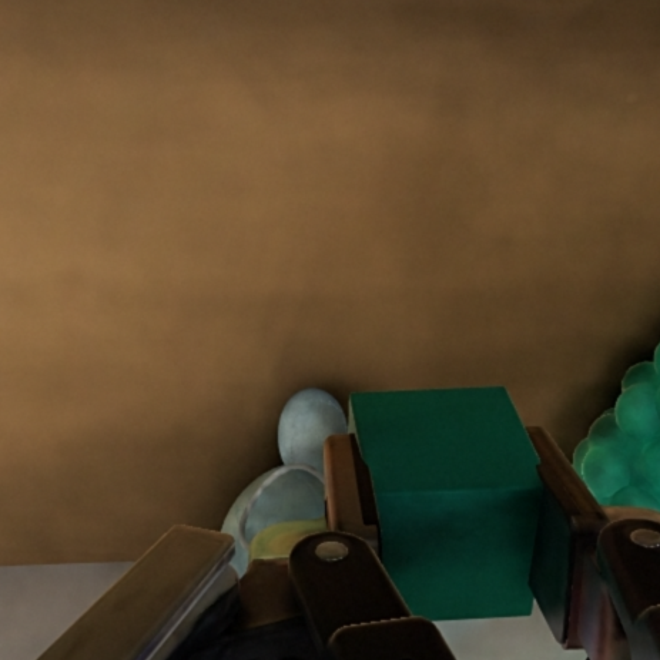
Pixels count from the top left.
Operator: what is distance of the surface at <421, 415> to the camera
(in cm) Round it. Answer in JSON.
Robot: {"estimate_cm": 16}
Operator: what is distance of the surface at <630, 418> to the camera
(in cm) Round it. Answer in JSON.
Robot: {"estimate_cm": 20}
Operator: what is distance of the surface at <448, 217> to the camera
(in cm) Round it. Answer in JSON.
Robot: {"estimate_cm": 19}
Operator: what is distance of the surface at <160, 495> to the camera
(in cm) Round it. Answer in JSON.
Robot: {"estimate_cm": 22}
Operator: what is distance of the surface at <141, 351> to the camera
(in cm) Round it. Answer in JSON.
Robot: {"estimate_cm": 20}
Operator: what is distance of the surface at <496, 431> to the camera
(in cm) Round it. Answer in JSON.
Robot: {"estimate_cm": 16}
